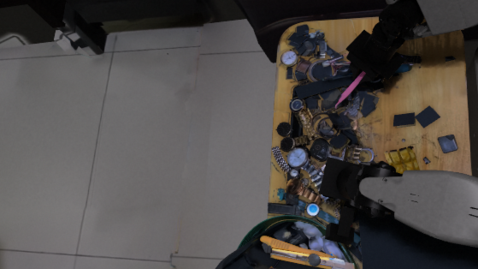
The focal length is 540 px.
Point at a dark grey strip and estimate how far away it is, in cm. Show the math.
Pixel: (311, 89)
Edges: (296, 93), (350, 78)
Span in the image = √((350 - 296)² + (93 - 78)²) = 56 px
Actual span ≈ 12.7 cm
Depth = focal length × actual span / span in the image = 540 × 12.7 / 56 = 122.5 cm
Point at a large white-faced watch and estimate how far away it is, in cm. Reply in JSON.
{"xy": [297, 161], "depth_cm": 120.6}
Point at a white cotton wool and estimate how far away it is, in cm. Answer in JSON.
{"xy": [314, 238], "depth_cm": 110.1}
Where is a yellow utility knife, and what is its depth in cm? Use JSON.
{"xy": [280, 249], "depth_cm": 110.4}
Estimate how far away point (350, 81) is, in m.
1.238
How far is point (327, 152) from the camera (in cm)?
120.9
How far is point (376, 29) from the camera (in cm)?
102.1
